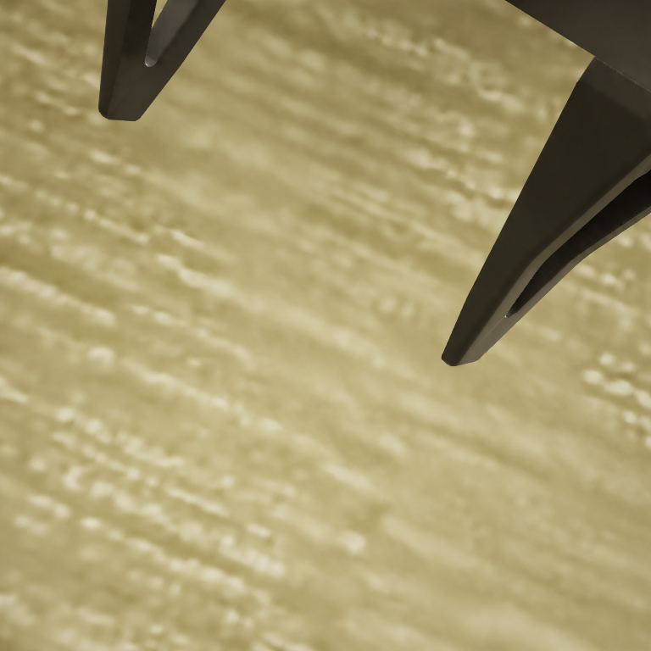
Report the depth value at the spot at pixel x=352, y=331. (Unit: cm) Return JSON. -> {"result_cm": 77.2}
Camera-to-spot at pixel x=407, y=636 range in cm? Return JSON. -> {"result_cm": 73.5}
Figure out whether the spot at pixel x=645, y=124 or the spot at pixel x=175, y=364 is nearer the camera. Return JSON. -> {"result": "spot at pixel x=645, y=124"}
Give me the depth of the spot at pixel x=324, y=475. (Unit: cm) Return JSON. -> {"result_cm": 75.3}
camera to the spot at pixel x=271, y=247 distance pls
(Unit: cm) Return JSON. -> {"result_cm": 78.3}
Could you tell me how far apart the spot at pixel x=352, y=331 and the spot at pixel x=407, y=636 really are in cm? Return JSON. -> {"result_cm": 13.6}
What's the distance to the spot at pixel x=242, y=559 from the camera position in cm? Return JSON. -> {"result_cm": 74.2}
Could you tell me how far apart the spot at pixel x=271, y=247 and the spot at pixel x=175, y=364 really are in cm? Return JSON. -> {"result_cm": 6.9}
